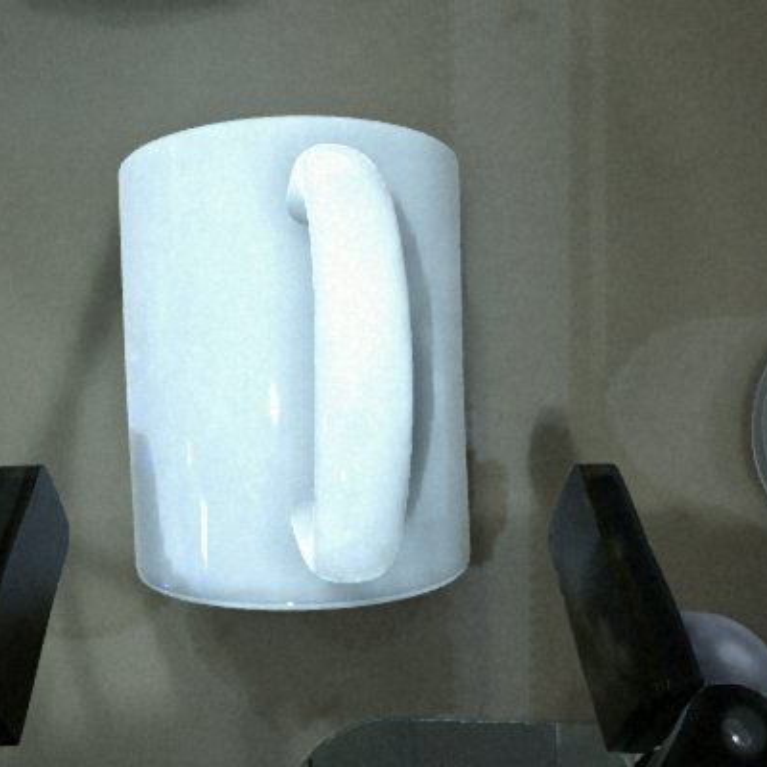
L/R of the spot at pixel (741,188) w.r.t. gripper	right
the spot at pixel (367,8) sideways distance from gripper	right 0.7 in
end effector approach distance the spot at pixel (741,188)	4.0 in
